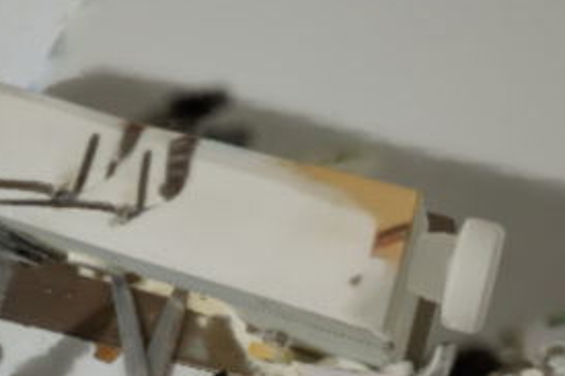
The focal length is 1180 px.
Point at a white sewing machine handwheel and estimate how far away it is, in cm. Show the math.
Location: (471, 274)
Edges: (441, 315), (465, 222)
Apparent span = √((465 − 441)² + (315 − 222)²) = 96 px
Real span ≈ 6.5 cm
Distance from the camera = focal length × real span ÷ apparent span = 1180 × 6.5 ÷ 96 = 79.9 cm
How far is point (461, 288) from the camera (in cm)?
77.8
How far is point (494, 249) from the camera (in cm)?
78.4
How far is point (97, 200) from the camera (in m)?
0.78
